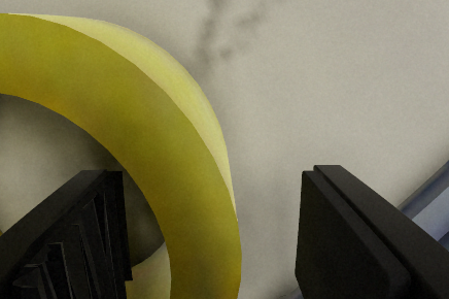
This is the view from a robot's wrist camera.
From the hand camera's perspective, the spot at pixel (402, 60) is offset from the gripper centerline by 42 mm up.
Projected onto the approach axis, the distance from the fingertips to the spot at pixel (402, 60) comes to 25 mm.
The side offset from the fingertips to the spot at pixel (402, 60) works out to 57 mm right.
